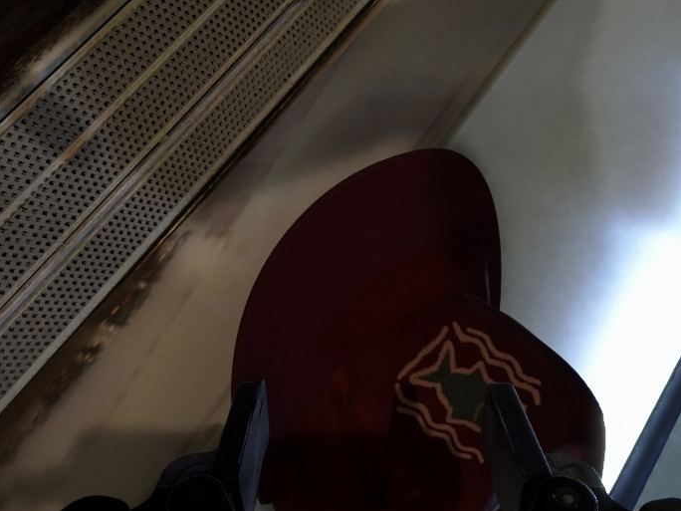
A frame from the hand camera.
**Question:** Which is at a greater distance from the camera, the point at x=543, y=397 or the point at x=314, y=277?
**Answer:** the point at x=543, y=397

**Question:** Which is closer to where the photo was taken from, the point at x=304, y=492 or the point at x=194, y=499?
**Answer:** the point at x=194, y=499

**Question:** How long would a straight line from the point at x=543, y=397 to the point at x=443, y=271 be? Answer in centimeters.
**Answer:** ~7.7 centimetres

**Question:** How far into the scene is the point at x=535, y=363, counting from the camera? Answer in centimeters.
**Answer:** ~26.1 centimetres

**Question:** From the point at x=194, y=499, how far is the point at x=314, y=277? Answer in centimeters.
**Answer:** ~11.9 centimetres

